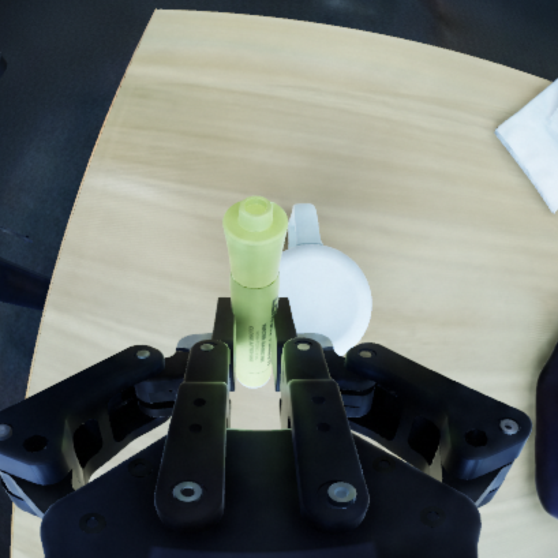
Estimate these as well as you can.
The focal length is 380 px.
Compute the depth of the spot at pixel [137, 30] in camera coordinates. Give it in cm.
120.0 cm
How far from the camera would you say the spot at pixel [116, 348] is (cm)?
30.3 cm
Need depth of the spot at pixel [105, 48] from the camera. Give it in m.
1.178 m
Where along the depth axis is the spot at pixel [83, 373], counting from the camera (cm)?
9.4 cm
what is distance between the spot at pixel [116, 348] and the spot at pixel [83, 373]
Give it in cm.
22.8 cm
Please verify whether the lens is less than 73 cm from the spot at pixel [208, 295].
yes
